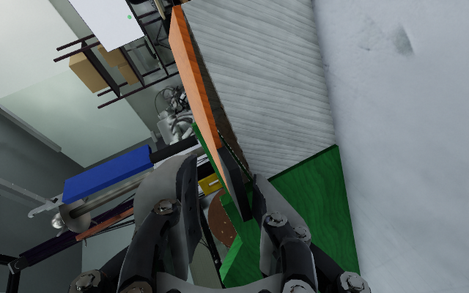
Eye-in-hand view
Quick question, how long is the blue rectangular block @ (125, 164) (inches)? Number only.
=> 6.6
In this image, which is closer: the steel utensil stand @ (72, 217) or the box @ (252, 76)?
=> box
